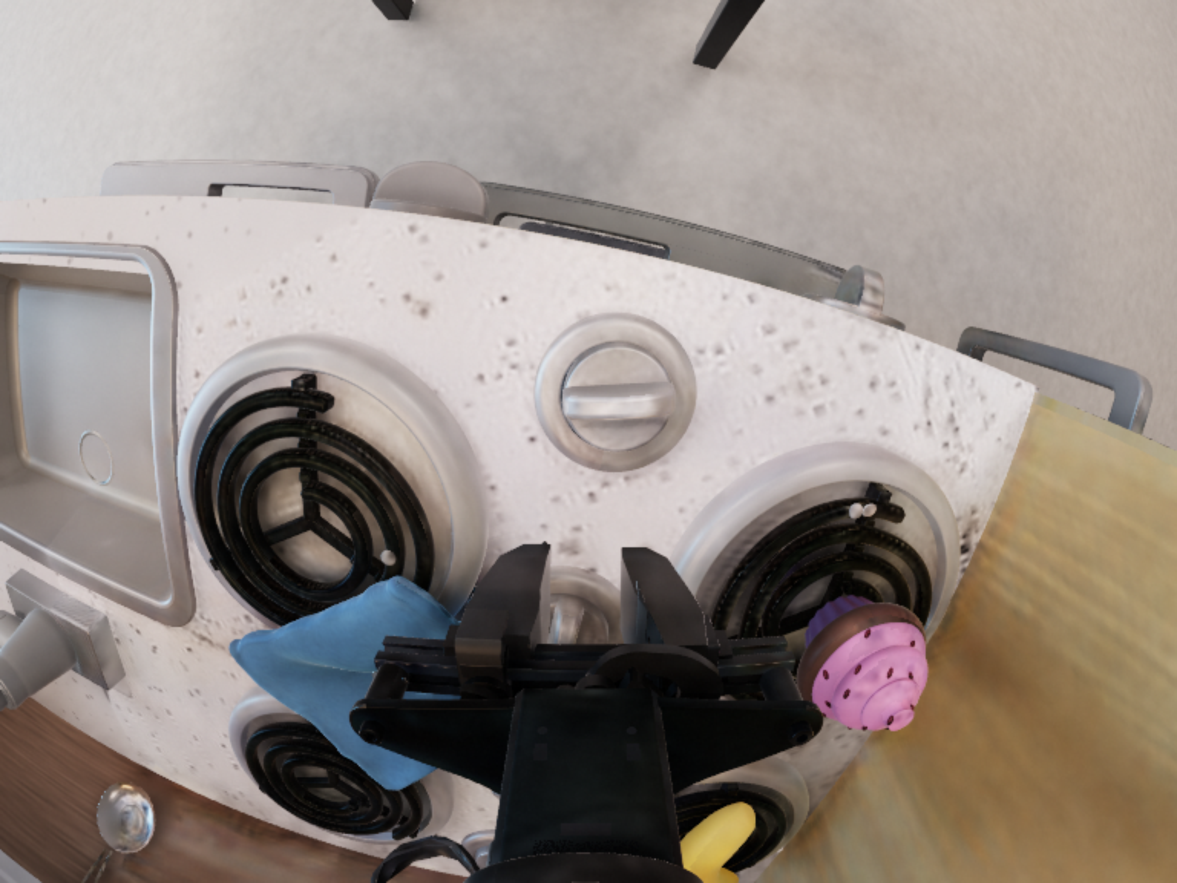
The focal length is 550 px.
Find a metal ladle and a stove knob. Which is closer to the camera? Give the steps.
Metal ladle: at (115, 823), depth ≈ 20.7 cm
Stove knob: at (629, 413), depth ≈ 16.4 cm
Depths: 16.4 < 20.7
Answer: stove knob
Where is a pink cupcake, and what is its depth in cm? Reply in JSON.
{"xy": [857, 669], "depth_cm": 15.0}
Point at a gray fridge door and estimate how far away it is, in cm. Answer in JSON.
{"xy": [1061, 361], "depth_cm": 21.5}
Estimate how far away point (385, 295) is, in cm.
17.2
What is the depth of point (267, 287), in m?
0.170
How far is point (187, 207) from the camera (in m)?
0.159
